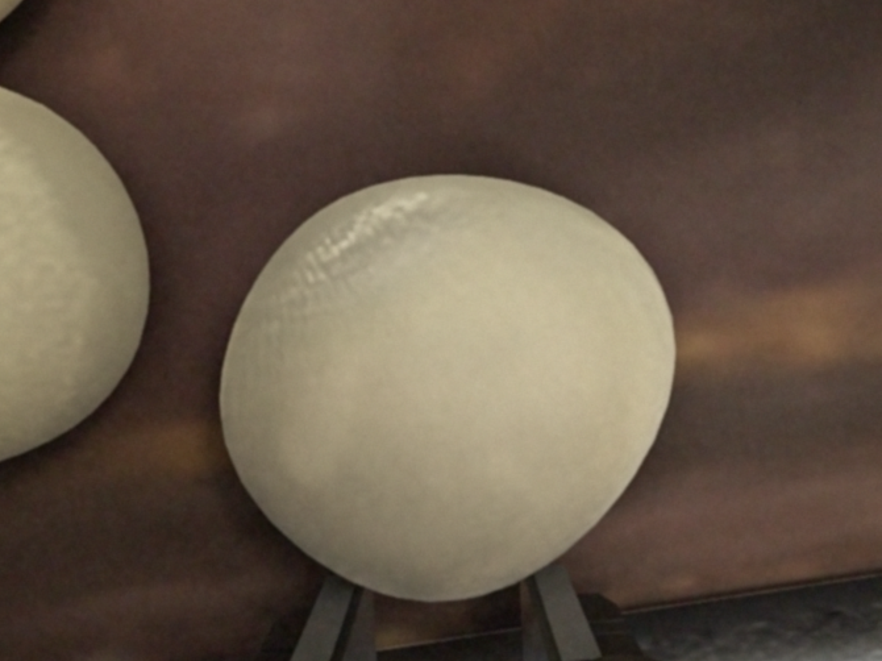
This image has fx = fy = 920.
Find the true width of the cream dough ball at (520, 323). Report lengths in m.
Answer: approx. 0.060 m
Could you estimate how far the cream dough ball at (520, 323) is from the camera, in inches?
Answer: approx. 4.7 in
